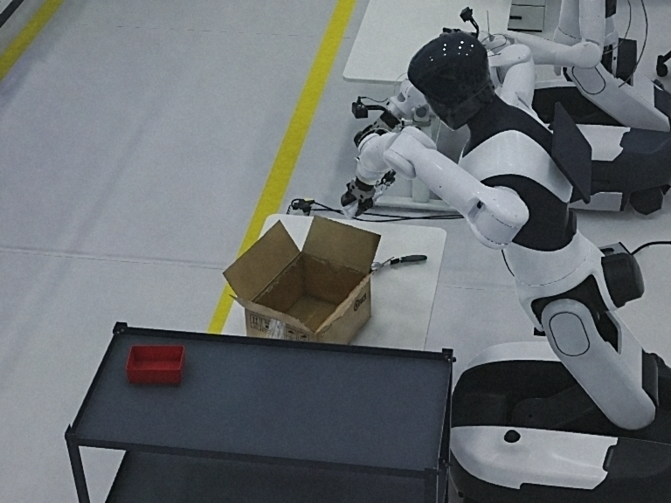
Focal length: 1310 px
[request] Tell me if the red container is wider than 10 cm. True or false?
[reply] True
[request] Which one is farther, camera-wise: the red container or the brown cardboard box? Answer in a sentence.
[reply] For the red container versus the brown cardboard box, the deeper object is the brown cardboard box.
